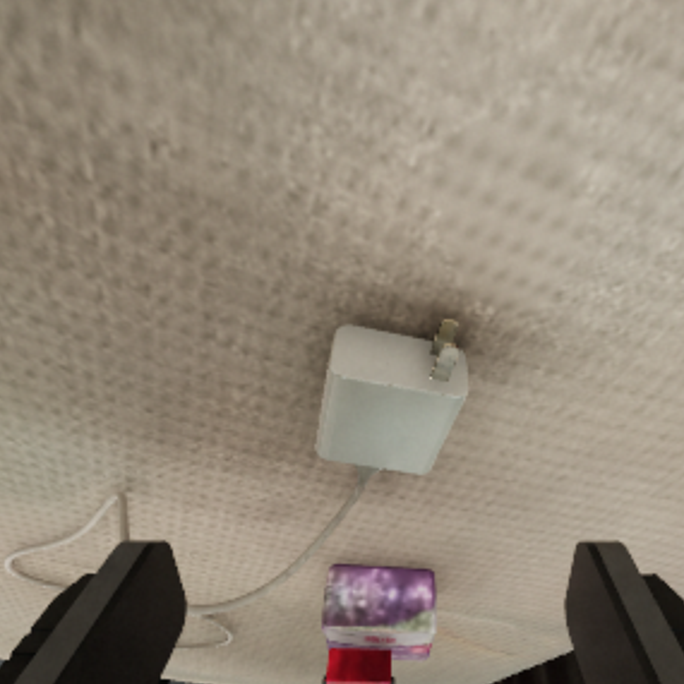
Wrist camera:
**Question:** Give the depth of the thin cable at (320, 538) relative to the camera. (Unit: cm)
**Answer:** about 23.7 cm

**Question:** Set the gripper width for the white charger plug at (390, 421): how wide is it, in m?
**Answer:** about 0.048 m

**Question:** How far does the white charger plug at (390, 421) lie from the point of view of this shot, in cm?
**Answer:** about 17.7 cm

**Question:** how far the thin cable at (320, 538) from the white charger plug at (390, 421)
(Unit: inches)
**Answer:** about 3.7 in

